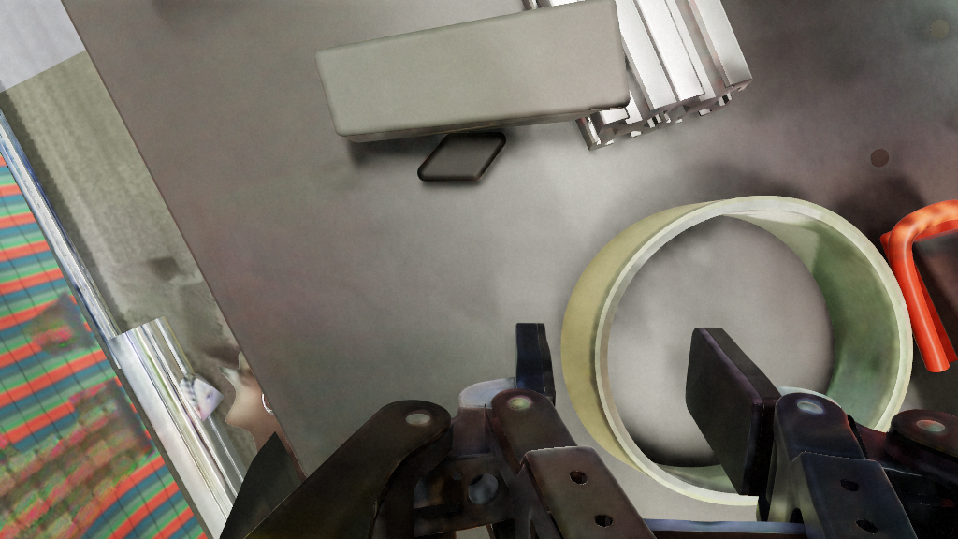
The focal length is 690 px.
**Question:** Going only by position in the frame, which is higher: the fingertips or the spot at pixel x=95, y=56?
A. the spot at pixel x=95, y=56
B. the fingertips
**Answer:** A

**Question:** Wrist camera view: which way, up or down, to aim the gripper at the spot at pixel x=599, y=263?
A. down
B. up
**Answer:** B

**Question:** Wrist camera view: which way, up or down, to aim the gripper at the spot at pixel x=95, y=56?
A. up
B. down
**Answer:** A

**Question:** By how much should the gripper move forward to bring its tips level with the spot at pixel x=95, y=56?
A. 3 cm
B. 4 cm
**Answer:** B

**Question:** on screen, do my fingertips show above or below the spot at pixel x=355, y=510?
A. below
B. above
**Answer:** B

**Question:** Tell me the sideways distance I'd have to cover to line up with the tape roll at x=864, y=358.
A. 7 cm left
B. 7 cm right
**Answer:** B

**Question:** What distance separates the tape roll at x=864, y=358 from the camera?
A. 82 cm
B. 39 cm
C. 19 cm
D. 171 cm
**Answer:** C

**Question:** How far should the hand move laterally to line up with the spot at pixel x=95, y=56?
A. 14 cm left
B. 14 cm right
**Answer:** A

